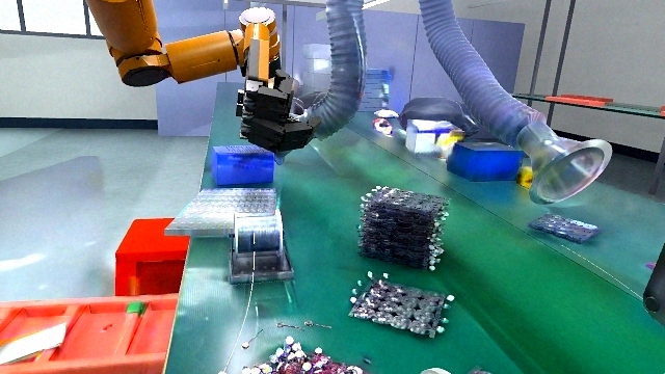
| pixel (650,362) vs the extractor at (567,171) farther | The extractor at (567,171). |
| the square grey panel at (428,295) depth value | 57.1 cm. |
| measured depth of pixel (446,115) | 176.5 cm. |
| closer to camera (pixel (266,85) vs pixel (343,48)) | Pixel (266,85). |
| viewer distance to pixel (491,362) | 45.4 cm. |
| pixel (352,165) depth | 129.1 cm. |
